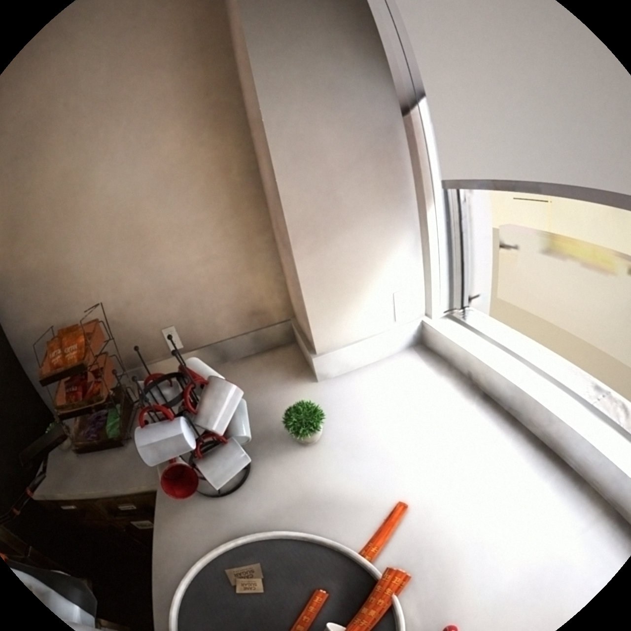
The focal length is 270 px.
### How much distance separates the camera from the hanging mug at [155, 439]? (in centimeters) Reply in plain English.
The hanging mug at [155, 439] appears at a camera distance of 42.1 cm.

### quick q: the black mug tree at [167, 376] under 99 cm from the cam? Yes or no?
Yes

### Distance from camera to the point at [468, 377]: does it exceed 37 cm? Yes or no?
Yes

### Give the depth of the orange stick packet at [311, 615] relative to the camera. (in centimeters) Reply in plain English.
The distance from the camera to the orange stick packet at [311, 615] comes out to 27.6 cm.

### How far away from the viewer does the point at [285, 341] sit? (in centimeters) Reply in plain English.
The point at [285, 341] is at a depth of 124.0 cm.

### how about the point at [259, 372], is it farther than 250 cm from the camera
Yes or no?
No

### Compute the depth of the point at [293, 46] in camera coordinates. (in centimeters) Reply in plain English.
In this image, the depth of the point at [293, 46] is roughly 52.3 cm.

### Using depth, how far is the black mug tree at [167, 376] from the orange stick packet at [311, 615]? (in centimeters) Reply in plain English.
Going straight from the black mug tree at [167, 376] to the orange stick packet at [311, 615] covers 60.8 cm.

